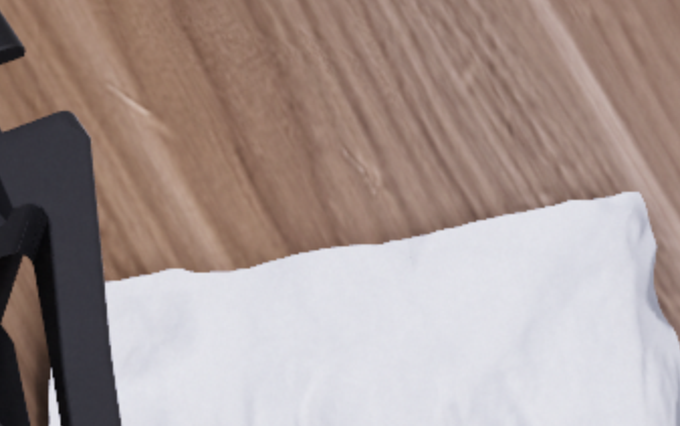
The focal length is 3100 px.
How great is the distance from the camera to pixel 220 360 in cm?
76.2

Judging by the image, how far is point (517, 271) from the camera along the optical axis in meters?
0.766

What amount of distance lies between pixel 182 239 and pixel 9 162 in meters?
0.215

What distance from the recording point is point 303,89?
79.2 centimetres

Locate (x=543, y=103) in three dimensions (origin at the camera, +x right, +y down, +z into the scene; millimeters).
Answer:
(52, -28, 789)

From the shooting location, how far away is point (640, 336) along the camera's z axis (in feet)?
2.478

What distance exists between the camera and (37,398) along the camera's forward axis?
76.2 cm

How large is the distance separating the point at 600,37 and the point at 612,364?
91mm

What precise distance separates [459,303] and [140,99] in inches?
3.90

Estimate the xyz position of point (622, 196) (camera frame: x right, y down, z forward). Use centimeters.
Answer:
(6.9, -0.4, 76.2)

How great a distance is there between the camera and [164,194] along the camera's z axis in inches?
30.79

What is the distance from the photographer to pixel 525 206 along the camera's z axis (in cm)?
77.8

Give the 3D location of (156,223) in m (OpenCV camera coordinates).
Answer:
(-0.046, 0.003, 0.779)

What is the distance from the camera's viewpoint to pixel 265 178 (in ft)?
2.569

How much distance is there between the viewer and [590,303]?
76.2 cm
